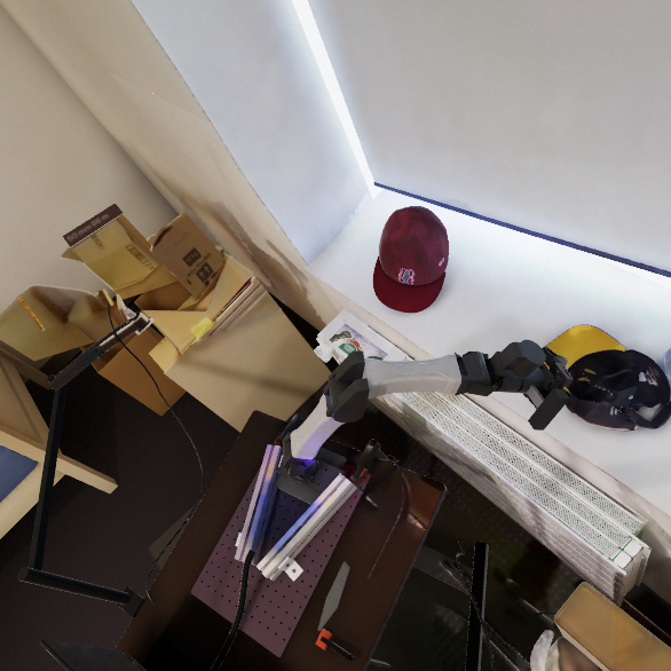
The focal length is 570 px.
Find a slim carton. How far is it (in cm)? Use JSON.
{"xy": [276, 366], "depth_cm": 227.2}
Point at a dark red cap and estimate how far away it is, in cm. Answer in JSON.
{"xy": [417, 282], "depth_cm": 148.9}
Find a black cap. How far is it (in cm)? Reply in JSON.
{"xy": [601, 363], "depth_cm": 125.5}
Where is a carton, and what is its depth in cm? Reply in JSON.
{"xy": [192, 273], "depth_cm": 197.2}
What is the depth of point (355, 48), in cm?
133.1
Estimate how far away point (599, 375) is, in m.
1.245
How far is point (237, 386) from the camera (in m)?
2.193
